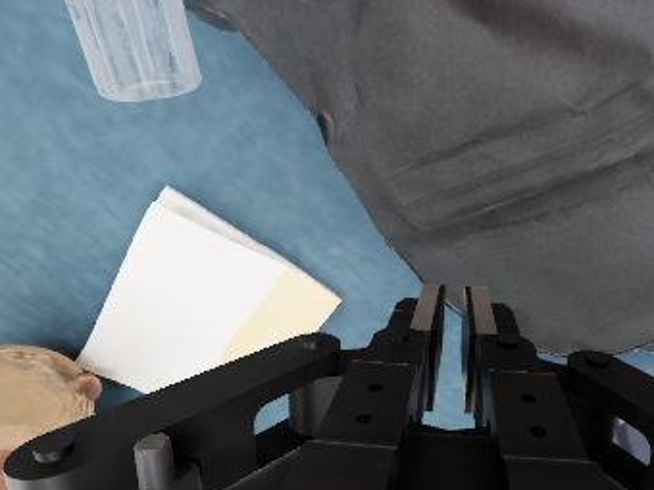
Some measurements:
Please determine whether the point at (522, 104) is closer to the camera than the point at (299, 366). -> No.
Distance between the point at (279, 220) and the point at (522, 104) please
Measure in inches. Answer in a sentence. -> From the point at (279, 220) to the point at (522, 104) it is 7.9 inches.
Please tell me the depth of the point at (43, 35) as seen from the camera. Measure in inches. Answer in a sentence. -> From the lens, the point at (43, 35) is about 14.3 inches away.
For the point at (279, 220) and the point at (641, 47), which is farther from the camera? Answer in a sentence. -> When the point at (279, 220) and the point at (641, 47) are compared by camera distance, the farther is the point at (279, 220).
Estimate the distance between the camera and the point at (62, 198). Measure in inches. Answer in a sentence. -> The distance from the camera to the point at (62, 198) is 16.8 inches.
